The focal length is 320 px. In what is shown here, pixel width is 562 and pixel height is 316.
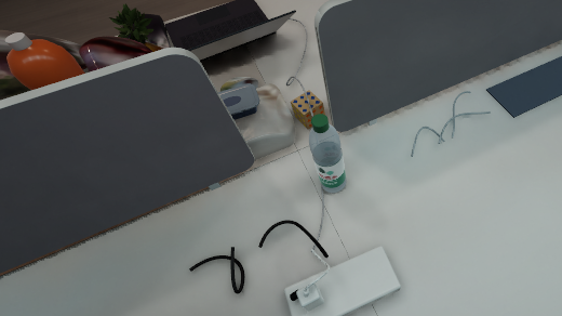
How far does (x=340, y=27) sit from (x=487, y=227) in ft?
1.578

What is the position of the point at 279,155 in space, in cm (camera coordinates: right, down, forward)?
(1.6, -0.9, 80.3)

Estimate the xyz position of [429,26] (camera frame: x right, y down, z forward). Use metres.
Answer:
(0.300, -0.262, 0.581)

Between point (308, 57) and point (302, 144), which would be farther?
point (308, 57)

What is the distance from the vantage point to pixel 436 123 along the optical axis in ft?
2.404

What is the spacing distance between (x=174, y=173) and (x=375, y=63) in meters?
0.454

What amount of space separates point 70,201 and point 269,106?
0.415 m

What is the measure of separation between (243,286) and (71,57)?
556 mm

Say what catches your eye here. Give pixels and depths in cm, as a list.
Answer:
- power strip [359, 278]: 57.0 cm
- clear plastic bottle [323, 153]: 57.2 cm
- laptop [215, 25]: 112.2 cm

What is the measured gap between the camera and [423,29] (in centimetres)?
58.3

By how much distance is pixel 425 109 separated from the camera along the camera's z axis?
0.763 meters

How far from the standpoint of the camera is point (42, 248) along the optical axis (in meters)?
0.771

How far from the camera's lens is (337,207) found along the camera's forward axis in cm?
68.9

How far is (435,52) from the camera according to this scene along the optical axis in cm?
64.1

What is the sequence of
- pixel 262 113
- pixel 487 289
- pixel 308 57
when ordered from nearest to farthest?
pixel 487 289 < pixel 262 113 < pixel 308 57

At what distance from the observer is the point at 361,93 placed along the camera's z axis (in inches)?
26.59

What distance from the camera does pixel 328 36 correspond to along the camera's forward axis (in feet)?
1.774

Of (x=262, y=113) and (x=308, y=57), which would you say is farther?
(x=308, y=57)
